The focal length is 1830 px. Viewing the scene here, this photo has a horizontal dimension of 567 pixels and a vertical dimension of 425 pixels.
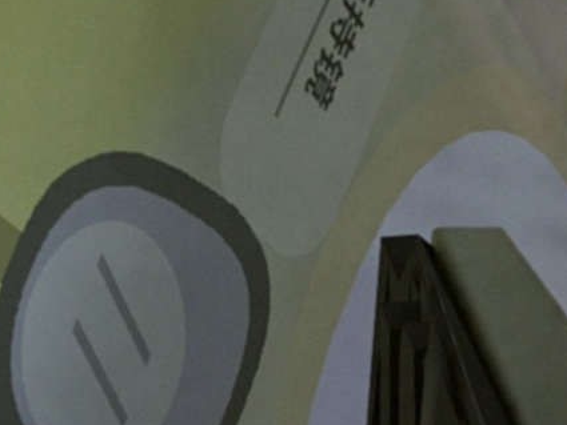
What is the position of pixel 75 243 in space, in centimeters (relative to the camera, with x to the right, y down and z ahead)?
(-2.0, 0.3, 17.4)

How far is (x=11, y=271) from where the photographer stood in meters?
0.17

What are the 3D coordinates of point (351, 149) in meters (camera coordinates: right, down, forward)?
(0.008, -0.007, 0.216)

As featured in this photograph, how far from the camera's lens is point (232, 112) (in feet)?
0.64

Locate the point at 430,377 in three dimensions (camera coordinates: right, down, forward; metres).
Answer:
(0.006, 0.007, 0.079)

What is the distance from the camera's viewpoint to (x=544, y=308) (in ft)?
0.28

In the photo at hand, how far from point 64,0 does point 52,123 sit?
0.01m

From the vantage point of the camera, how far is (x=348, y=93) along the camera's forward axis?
0.700ft

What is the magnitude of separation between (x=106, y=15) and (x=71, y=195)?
0.68 inches

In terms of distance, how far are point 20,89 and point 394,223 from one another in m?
0.07

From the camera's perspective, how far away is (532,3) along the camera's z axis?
0.28m

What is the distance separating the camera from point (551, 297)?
88 mm

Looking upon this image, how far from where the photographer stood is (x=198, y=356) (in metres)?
0.20

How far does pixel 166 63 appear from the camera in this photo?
0.18 metres

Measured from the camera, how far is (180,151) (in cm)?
18.8
